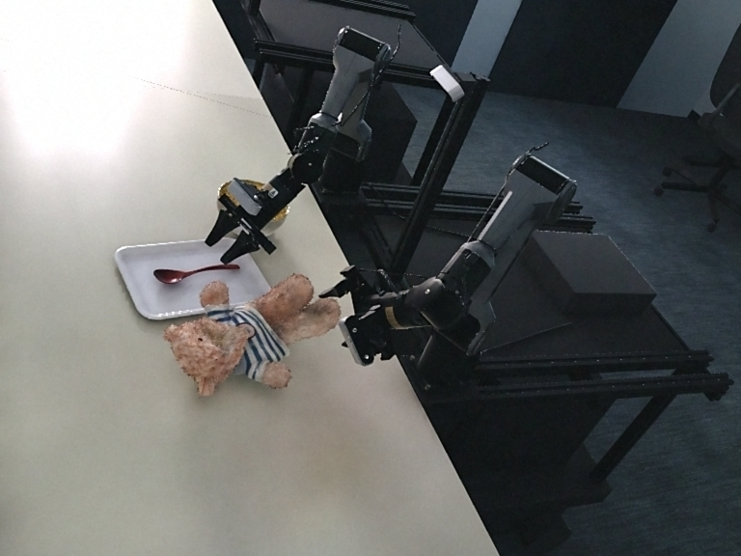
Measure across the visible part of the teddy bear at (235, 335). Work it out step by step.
True size: about 27.6 cm
Edges: (168, 342), (334, 327)
Size in pixels = sqrt((334 - 168)^2 + (342 - 327)^2) = 167 px
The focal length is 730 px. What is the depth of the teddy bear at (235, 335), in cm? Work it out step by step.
Depth = focal length * true size / size in pixels = 730 * 27.6 / 167 = 120.6 cm
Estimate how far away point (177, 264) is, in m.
1.390
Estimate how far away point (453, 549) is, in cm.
110.3
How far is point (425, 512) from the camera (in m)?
1.139
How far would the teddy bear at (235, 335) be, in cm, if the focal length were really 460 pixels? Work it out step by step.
Depth = focal length * true size / size in pixels = 460 * 27.6 / 167 = 76.0 cm
